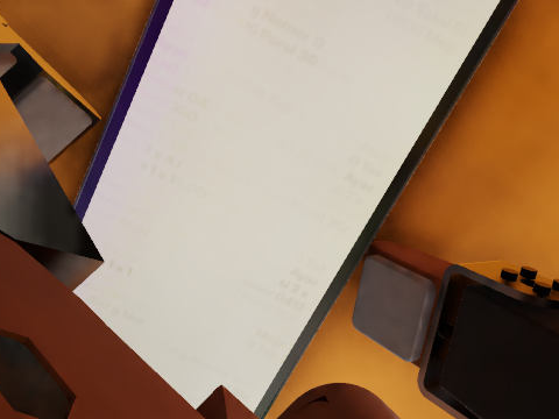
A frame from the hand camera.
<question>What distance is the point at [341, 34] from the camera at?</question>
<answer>That's 14.6 cm.</answer>
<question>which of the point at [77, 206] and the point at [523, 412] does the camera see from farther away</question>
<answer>It's the point at [77, 206].</answer>
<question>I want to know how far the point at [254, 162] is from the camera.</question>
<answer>Roughly 15.8 cm from the viewpoint.</answer>
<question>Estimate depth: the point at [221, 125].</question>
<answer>Approximately 15.6 cm.</answer>
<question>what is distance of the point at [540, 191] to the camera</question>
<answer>I'd estimate 16.8 cm.</answer>
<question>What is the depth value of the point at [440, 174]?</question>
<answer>16.8 cm.</answer>
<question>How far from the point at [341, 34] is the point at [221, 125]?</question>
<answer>It comes to 3.9 cm.</answer>
